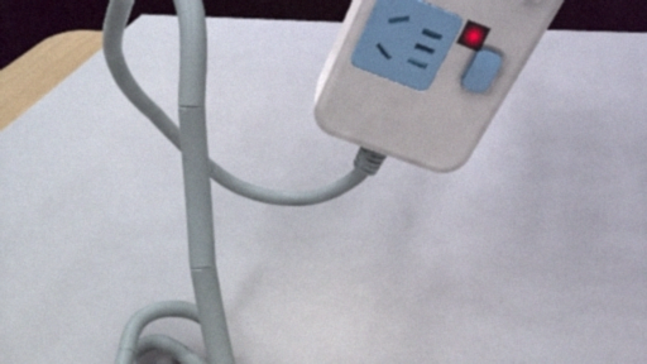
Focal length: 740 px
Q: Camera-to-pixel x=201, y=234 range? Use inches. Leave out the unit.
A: 7.6
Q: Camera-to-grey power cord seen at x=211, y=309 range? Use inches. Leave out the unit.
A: 7.7
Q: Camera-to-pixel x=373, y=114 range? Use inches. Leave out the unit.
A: 12.0
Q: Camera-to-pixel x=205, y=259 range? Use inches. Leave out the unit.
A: 7.6
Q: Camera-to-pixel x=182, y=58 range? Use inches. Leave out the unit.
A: 7.4
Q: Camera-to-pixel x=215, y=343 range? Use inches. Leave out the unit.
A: 7.7
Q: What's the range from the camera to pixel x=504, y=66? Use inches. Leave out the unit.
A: 11.5
